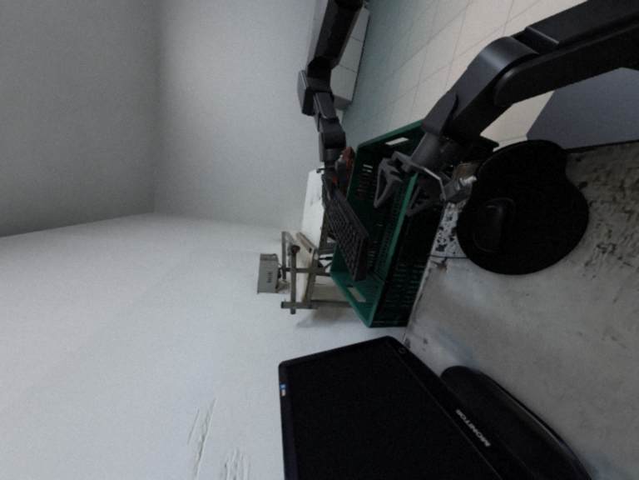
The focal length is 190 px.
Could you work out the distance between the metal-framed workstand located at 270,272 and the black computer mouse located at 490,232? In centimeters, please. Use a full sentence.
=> Taking depth into account, the metal-framed workstand located at 270,272 and the black computer mouse located at 490,232 are 111.3 centimeters apart.
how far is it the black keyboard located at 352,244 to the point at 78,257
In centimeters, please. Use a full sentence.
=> The vector from the black keyboard located at 352,244 to the point at 78,257 has a length of 186.2 centimeters.
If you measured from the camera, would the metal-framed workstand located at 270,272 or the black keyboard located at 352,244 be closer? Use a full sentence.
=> Of the metal-framed workstand located at 270,272 and the black keyboard located at 352,244, nearest the camera position is the black keyboard.
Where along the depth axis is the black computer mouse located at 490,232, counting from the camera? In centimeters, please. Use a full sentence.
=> By my estimate, the black computer mouse located at 490,232 is 36.4 centimeters from the camera.
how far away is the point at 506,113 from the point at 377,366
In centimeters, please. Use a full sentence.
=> The segment joining the point at 377,366 and the point at 506,113 has a length of 147.7 centimeters.
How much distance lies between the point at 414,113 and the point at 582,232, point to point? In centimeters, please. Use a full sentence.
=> As the crow flies, the point at 414,113 to the point at 582,232 is 193.2 centimeters.
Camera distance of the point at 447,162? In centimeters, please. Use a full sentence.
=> The camera is separated from the point at 447,162 by 31.1 centimeters.
